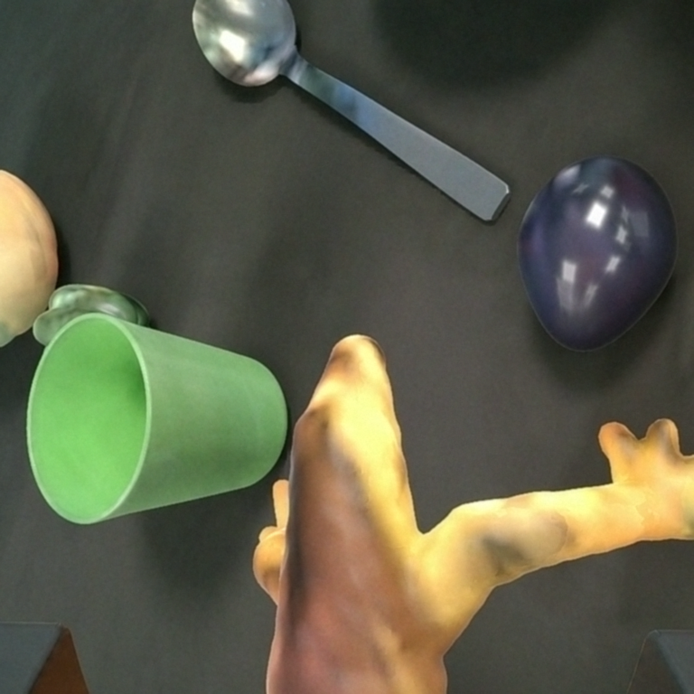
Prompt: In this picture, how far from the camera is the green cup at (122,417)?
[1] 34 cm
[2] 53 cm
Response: [1] 34 cm

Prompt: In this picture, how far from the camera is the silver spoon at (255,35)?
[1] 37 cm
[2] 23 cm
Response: [1] 37 cm

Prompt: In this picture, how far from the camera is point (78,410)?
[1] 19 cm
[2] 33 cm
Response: [2] 33 cm

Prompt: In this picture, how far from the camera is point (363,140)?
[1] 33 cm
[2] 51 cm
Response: [1] 33 cm

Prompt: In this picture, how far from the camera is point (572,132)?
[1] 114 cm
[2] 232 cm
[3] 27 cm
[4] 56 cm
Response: [3] 27 cm

